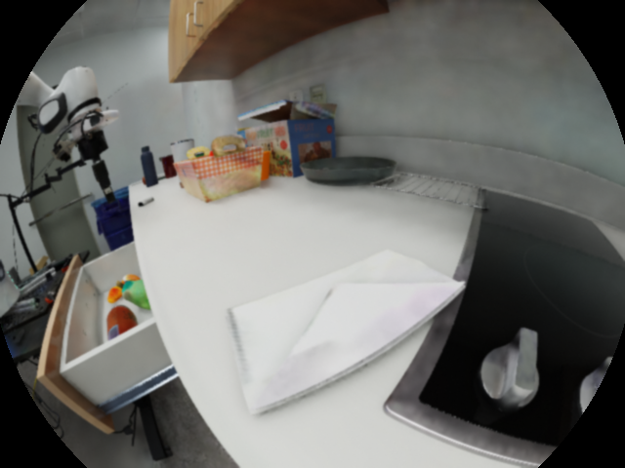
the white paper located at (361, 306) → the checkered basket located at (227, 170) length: 42.2 cm
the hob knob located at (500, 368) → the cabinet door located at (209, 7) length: 86.8 cm
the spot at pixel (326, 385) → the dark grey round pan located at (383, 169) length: 42.5 cm
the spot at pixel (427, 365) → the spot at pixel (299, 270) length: 13.4 cm
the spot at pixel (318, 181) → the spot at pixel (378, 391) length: 43.1 cm
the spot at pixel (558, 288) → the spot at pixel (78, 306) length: 70.0 cm
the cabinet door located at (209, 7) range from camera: 35.2 cm
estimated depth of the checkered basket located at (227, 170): 44.7 cm
